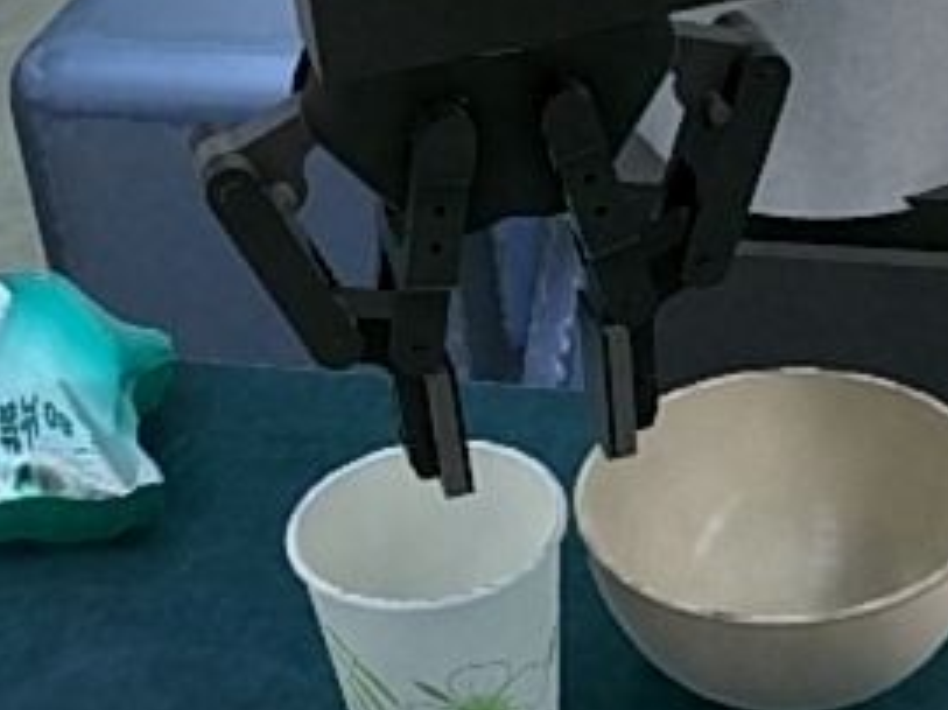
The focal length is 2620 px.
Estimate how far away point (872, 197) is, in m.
0.914
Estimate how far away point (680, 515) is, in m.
0.766
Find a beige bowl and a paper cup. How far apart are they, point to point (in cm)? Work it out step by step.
Beige bowl: at (834, 543), depth: about 76.6 cm
Paper cup: at (372, 536), depth: about 71.9 cm
Offset in the image plane: about 13.3 cm
Depth offset = 76.6 - 71.9 = 4.7 cm
Straight-line distance = sqrt(offset in the image plane^2 + depth offset^2) = sqrt(13.3^2 + 4.7^2) = 14.1 cm
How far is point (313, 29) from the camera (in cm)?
47.5
